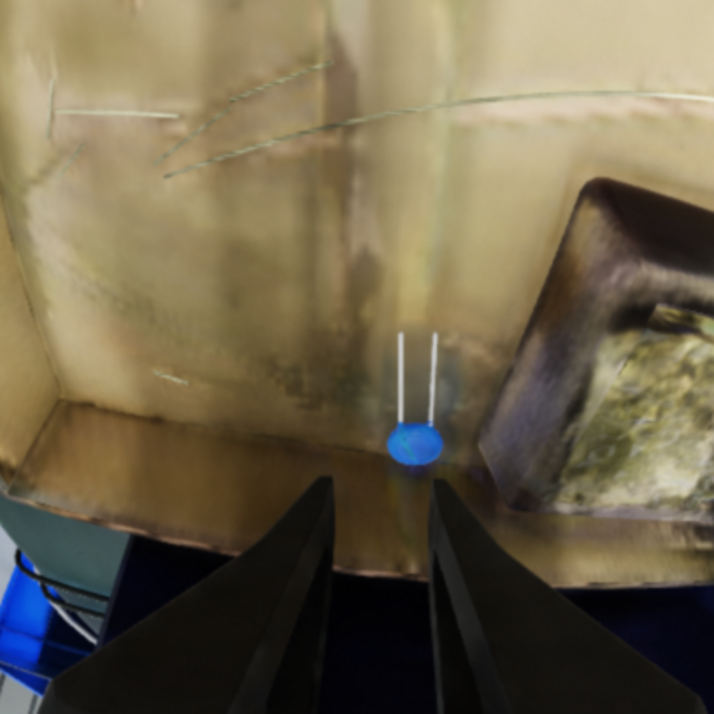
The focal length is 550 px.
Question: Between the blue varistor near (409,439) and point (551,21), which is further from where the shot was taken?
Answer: The blue varistor near (409,439).

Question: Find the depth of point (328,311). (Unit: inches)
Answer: ~4 in.

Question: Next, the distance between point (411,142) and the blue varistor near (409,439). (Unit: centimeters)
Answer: ~7 cm.

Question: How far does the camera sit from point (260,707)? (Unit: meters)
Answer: ~0.05 m.

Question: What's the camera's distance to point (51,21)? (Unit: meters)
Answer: ~0.07 m.

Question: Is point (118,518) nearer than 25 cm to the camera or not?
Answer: Yes.

